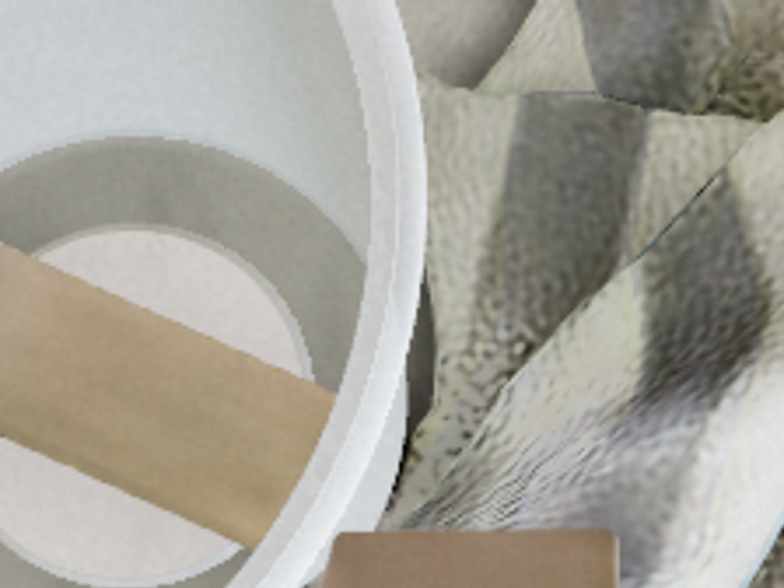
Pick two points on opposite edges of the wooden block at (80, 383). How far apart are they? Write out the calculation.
Physical size ≈ 2.5 cm
Endpoints: (47, 458), (119, 297)
Size in pixels = √((119 − 47)² + (458 − 297)²) = 176 px
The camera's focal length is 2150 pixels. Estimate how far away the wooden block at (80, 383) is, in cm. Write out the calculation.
Distance from the camera = focal length × physical size ÷ size in pixels = 2150 × 2.5 ÷ 176 = 30.5 cm
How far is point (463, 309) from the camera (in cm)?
31.5
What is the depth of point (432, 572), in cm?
9.8
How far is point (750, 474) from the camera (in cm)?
24.1
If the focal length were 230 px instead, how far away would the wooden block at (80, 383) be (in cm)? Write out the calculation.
Distance from the camera = focal length × physical size ÷ size in pixels = 230 × 2.5 ÷ 176 = 3.3 cm
